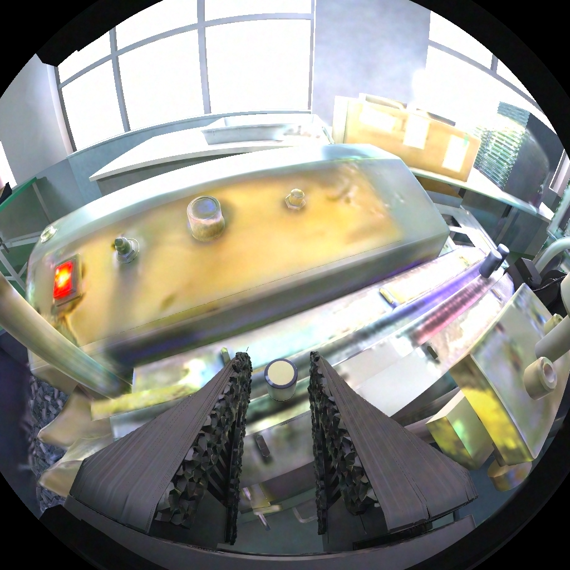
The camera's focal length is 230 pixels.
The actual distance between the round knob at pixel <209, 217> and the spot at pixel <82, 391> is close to 122mm.
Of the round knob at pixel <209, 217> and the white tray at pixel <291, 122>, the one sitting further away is the white tray.
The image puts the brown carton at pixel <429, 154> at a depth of 581mm.
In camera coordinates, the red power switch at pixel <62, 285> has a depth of 100mm.
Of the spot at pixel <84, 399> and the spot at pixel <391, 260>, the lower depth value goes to the spot at pixel <84, 399>.
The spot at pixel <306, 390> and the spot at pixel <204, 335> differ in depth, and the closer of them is the spot at pixel <306, 390>.
